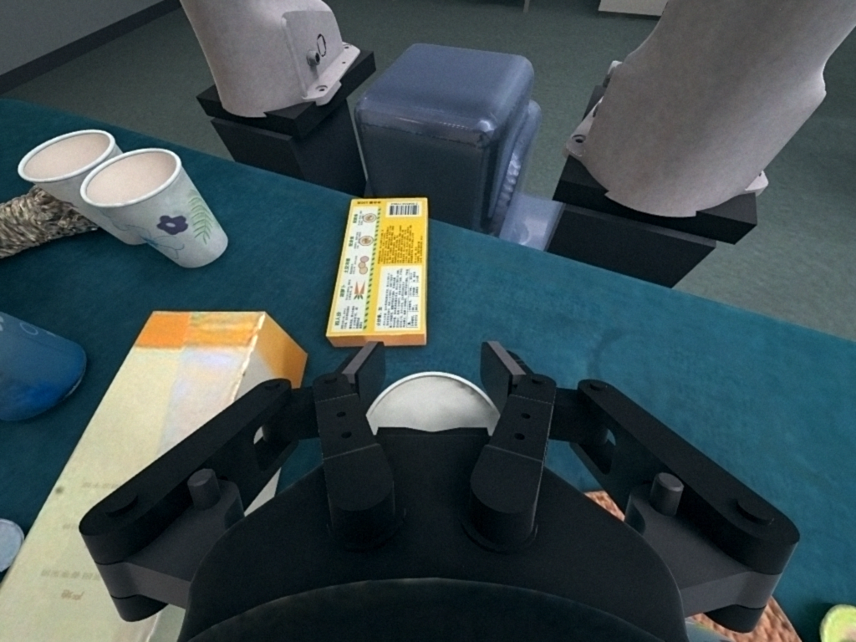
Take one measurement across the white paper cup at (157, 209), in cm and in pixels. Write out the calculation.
Actual size ≈ 6.8 cm
Opposite edges: (139, 237), (184, 170)
Apparent size = √((184 - 139)² + (237 - 170)²) = 81 px
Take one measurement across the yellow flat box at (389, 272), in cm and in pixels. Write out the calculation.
Actual size ≈ 7.6 cm
Opposite edges: (338, 271), (427, 273)
Apparent size = √((427 - 338)² + (273 - 271)²) = 89 px
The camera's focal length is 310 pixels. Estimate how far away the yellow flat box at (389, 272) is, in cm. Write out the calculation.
Depth = focal length × actual size / apparent size = 310 × 7.6 / 89 = 26.5 cm
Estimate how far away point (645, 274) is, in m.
0.346
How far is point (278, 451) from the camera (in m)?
0.104
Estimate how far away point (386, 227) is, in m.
0.289
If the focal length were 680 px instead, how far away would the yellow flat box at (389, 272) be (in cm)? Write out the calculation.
Depth = focal length × actual size / apparent size = 680 × 7.6 / 89 = 58.1 cm
